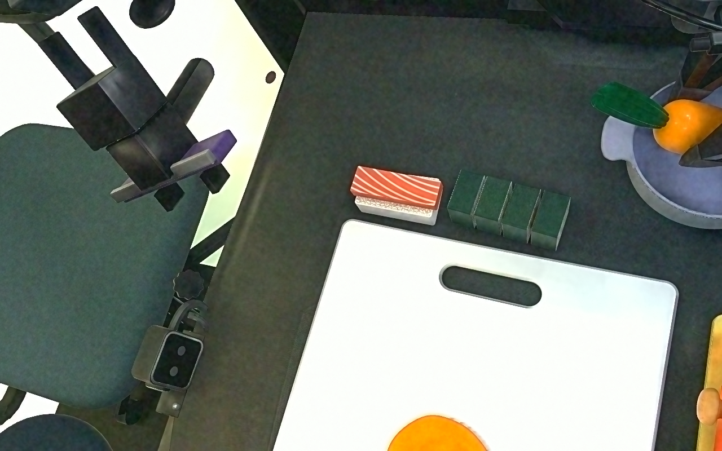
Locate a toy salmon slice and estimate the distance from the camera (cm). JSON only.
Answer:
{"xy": [410, 191], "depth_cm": 50.7}

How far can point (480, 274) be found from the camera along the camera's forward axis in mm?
499

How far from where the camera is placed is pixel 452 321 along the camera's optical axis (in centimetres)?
48.7

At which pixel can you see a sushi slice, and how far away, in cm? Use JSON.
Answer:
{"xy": [551, 209], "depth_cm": 46.6}

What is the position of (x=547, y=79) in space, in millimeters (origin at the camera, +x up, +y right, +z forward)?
(133, 171, 545)

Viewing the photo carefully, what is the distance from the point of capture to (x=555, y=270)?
0.479 meters

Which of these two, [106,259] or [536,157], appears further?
[106,259]

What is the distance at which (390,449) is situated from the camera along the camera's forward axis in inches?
18.07

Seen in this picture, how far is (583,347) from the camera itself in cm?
45.5

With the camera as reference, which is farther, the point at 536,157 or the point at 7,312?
the point at 7,312

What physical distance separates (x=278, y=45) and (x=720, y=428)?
38.67 inches

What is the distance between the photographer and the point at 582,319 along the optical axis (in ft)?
1.514

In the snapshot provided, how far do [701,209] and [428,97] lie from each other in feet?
0.827

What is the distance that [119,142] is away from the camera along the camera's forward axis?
1.331 ft

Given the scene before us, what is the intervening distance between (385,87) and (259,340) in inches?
10.63

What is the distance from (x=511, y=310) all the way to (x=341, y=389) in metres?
0.152

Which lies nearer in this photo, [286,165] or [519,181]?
[519,181]

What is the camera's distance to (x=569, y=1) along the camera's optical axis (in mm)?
522

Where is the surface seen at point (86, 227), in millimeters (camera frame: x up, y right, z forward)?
(-3, -481, 1044)
